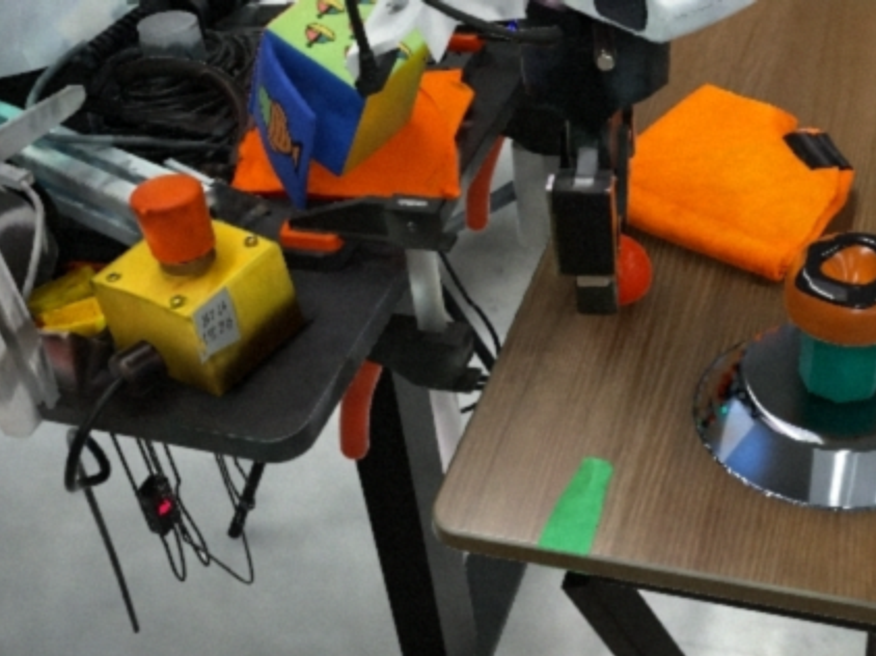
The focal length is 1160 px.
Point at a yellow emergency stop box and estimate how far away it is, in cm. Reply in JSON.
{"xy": [177, 287], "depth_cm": 60.7}
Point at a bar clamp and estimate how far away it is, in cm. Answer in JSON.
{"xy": [374, 219], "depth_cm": 68.1}
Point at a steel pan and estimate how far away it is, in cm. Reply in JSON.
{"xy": [742, 412], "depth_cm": 56.1}
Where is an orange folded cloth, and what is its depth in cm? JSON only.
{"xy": [725, 179], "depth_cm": 71.2}
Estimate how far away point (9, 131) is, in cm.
63.5
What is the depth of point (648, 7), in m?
0.467
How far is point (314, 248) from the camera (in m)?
0.695
